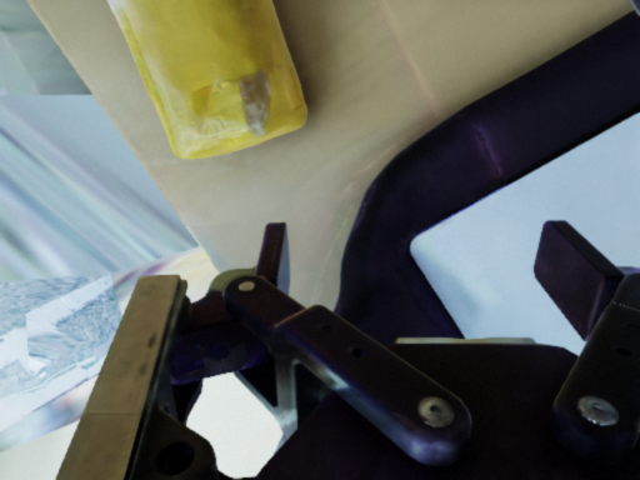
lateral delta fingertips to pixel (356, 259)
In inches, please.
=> left: 0.5in
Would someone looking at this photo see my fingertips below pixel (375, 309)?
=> no
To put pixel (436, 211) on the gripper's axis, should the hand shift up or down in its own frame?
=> down
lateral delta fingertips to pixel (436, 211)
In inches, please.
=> right: 1.1in
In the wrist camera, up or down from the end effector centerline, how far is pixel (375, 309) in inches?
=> down: 2.3in
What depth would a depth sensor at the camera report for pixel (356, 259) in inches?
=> about 9.3in
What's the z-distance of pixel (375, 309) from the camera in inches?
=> about 9.0in
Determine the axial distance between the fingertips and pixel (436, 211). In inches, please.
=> about 2.5in
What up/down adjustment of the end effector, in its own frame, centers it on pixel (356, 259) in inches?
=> down: 1.6in
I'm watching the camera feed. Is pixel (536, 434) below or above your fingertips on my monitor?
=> below
